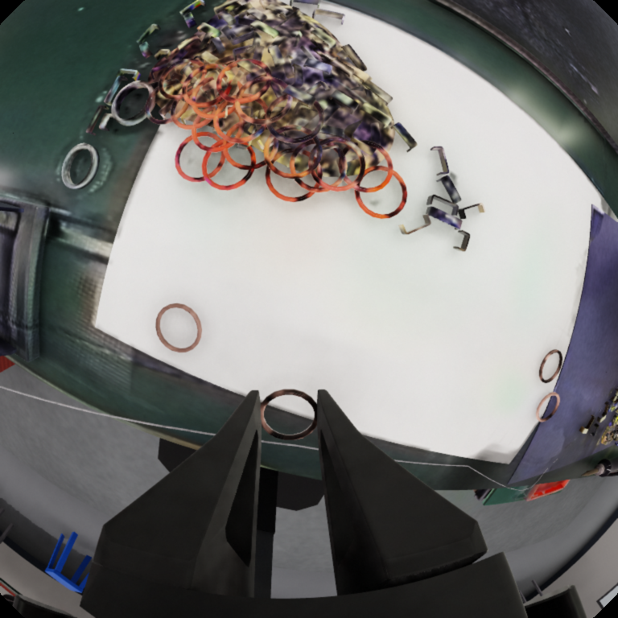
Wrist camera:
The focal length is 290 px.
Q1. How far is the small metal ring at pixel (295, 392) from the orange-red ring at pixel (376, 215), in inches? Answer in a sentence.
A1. The small metal ring at pixel (295, 392) and the orange-red ring at pixel (376, 215) sit about 3.1 inches from each other.

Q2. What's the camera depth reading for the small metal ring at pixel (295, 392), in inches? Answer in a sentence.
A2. In this image, the depth of the small metal ring at pixel (295, 392) is roughly 4.1 inches.

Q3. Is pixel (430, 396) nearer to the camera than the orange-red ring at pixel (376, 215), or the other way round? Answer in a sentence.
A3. Comparing the orange-red ring at pixel (376, 215) with pixel (430, 396), the nearer to the camera is the orange-red ring at pixel (376, 215).

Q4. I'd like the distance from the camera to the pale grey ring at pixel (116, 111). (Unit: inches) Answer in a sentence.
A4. Seen from the camera, the pale grey ring at pixel (116, 111) lies at a depth of 3.8 inches.

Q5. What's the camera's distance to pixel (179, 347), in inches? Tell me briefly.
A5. Pixel (179, 347) sits 5.1 inches from the camera.

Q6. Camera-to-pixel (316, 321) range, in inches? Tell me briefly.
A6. From the lens, pixel (316, 321) is about 5.1 inches away.

